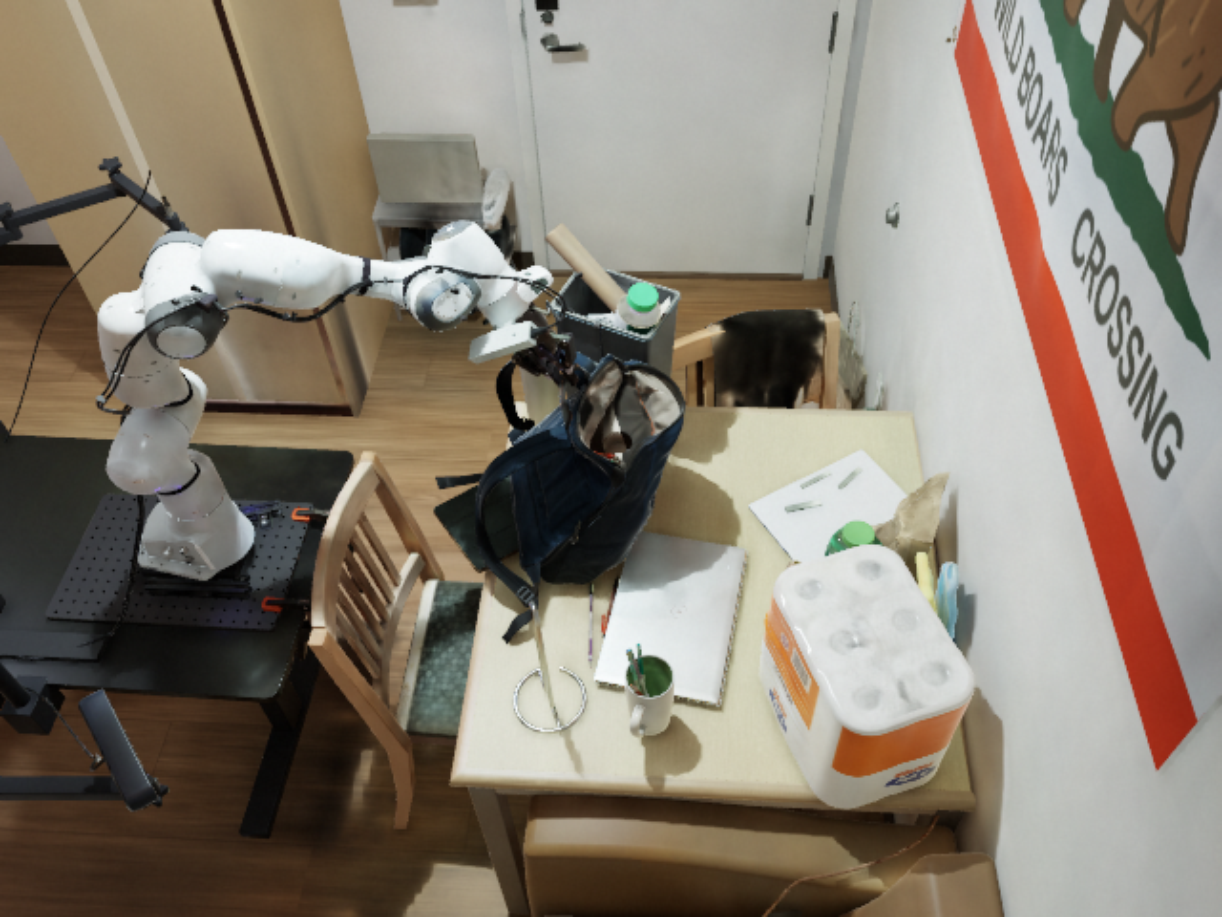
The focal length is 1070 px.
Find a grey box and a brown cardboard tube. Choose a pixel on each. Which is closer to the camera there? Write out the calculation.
Grey box: pixel (424, 165), depth ~ 337.2 cm
Brown cardboard tube: pixel (598, 283), depth ~ 214.5 cm
Comparison: 214.5 < 337.2
Closer: brown cardboard tube
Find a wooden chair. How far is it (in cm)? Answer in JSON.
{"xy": [442, 705], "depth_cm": 228.3}
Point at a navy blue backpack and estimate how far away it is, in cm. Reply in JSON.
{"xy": [573, 545], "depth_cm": 202.1}
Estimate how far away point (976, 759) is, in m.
1.80
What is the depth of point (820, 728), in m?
1.69
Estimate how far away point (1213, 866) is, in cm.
100.3
